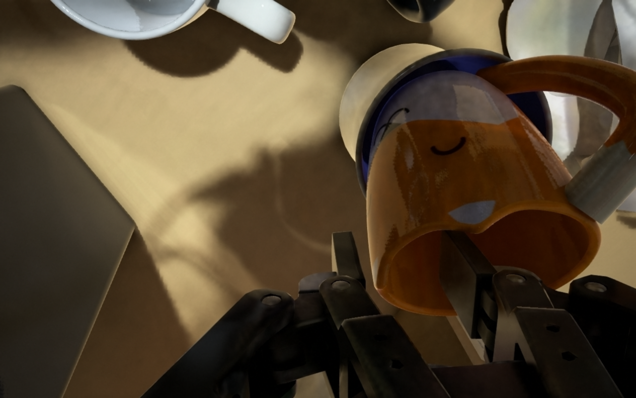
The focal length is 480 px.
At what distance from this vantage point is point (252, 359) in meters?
0.126

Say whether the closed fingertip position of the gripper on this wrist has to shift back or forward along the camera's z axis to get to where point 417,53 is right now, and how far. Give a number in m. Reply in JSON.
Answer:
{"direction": "forward", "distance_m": 0.073}

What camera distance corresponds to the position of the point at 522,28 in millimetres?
274

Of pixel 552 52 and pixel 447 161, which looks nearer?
pixel 447 161

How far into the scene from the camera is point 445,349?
0.303 meters

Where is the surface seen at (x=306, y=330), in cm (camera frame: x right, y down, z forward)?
(-0.3, 3.2, 11.7)

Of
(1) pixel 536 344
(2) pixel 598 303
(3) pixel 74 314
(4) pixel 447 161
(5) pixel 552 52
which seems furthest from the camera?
(5) pixel 552 52

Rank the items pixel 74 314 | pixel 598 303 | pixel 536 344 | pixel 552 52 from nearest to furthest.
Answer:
pixel 536 344, pixel 598 303, pixel 74 314, pixel 552 52

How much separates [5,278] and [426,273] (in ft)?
0.588

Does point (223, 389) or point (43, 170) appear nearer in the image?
point (223, 389)

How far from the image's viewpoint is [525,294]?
11.7cm

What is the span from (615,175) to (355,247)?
0.087 m

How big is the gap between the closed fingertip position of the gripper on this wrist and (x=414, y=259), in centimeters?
5.9

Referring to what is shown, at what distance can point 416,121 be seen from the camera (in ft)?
0.632

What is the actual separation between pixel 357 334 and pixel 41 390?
0.143 m

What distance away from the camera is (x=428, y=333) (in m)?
0.327

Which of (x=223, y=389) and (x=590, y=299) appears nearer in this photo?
(x=223, y=389)

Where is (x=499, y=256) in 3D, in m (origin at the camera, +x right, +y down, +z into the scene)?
(0.086, 0.027, 0.225)

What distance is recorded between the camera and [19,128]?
254 mm

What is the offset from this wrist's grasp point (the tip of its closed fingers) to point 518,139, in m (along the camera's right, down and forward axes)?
(0.046, -0.042, 0.003)

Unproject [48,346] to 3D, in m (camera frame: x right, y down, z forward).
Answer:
(-0.108, 0.059, 0.191)

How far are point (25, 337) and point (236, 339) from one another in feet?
0.413

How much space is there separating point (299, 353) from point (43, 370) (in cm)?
12.1

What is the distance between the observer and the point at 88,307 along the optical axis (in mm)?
227

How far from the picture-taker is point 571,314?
0.392ft

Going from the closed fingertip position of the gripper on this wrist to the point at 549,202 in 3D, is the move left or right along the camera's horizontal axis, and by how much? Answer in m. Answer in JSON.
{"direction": "right", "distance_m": 0.048}

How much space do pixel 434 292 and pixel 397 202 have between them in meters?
0.066
